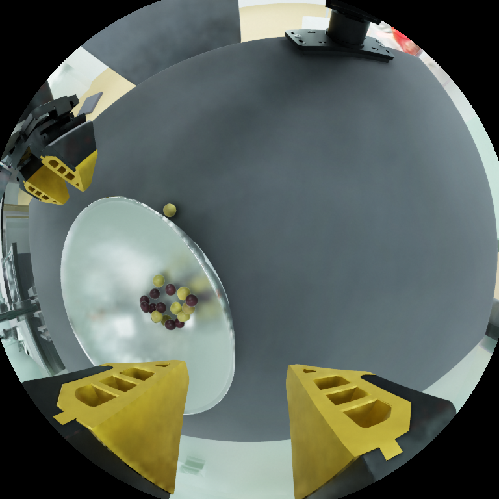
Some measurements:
**Say how far the tool tip is from point [244, 45]. Reply in plain English.**
Looks like 416 mm.

**Tell me whether the jaws would still fall short of point [75, 290] once pushed 40 mm along their axis. (yes/no)**
yes

**State the lateral offset of point [75, 290] with respect to the gripper tips. Reply in plain English.**
202 mm to the left, more or less.

**Tell the distance of the fingers tips to point [211, 75]. Reply in plain English.**
About 339 mm.

**in gripper frame, up/down to point [75, 290]? Reply in plain English.**
Just 6 mm up.

